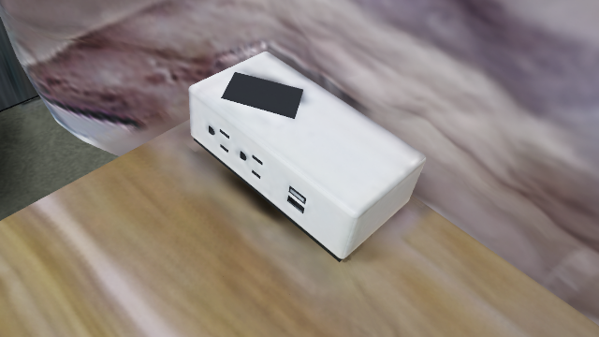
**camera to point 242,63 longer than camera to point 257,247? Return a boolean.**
true

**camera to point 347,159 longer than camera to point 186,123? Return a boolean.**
false

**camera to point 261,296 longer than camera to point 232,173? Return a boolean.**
false

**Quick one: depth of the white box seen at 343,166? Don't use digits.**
two hundred eighty-two millimetres

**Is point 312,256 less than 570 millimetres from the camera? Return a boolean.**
true

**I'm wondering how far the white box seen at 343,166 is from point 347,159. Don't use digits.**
six millimetres

